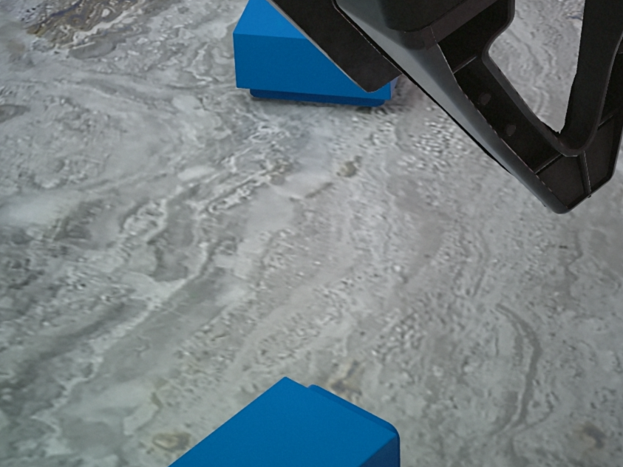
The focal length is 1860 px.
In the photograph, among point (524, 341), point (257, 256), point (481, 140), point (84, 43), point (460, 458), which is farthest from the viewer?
point (84, 43)

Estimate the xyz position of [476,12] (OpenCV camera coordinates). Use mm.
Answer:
(25, -33, 280)

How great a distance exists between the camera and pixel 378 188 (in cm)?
53.4

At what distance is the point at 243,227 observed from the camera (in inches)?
20.49

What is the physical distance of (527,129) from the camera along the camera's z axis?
33.0 cm

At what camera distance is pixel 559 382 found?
46.1cm

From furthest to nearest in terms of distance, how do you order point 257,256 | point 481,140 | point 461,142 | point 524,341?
point 461,142
point 257,256
point 524,341
point 481,140

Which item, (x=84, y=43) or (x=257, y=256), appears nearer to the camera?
(x=257, y=256)

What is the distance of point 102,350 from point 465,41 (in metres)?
0.209

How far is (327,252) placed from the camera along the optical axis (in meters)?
0.510

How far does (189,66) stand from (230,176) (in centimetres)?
6.6

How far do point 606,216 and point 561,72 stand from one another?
0.261ft

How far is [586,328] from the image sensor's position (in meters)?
0.478

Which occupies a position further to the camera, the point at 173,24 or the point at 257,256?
the point at 173,24

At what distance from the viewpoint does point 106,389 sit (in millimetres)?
465

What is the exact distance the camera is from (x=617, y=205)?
1.717 feet

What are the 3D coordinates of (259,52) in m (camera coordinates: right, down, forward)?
(-0.016, -0.055, 0.562)

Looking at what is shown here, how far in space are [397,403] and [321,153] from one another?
0.116 metres

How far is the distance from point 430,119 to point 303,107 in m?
0.040

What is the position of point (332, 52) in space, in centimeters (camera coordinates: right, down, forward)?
(0.4, -3.6, 37.4)

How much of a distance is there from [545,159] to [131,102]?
265mm

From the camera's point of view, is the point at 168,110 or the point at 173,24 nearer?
the point at 168,110

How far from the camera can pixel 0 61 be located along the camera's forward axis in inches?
23.66
